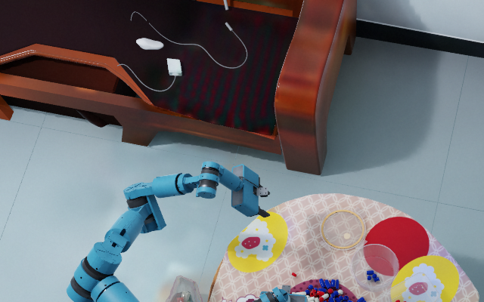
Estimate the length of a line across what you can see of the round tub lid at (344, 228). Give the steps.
Real span ≈ 15.2 cm
Opposite edges: (320, 229), (365, 228)
Apparent span = √((365 − 320)² + (229 − 228)²) = 45 px
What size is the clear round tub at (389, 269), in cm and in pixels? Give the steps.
Real span ≈ 16.0 cm
Opposite edges: (357, 283), (391, 249)
Apparent span = √((391 − 357)² + (283 − 249)²) = 48 px
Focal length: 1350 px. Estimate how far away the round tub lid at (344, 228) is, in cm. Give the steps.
Depth = focal length × real span / apparent span = 1350 × 15.2 / 45 = 456.0 cm
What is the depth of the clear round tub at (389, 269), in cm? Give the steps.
Depth = focal length × real span / apparent span = 1350 × 16.0 / 48 = 450.0 cm
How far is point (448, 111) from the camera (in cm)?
527.4
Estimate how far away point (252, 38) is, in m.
5.064
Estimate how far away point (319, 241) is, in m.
4.471
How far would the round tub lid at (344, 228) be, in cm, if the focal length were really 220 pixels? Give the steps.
Depth = focal length × real span / apparent span = 220 × 15.2 / 45 = 74.3 cm
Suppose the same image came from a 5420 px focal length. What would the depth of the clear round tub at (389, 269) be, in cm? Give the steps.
Depth = focal length × real span / apparent span = 5420 × 16.0 / 48 = 1806.7 cm
